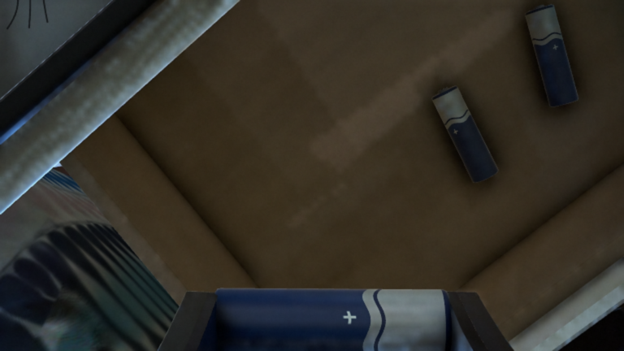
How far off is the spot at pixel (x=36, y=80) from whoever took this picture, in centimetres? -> 16.4 centimetres from the camera.
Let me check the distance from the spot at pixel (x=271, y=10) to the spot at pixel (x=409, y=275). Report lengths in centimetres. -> Approximately 15.7 centimetres.
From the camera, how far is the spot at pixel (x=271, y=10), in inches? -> Approximately 15.2 inches.
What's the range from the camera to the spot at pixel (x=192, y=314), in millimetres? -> Somewhere near 142 millimetres.
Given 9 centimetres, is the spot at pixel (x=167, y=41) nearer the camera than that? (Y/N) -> N.
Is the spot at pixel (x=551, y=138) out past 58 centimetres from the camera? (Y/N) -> N.
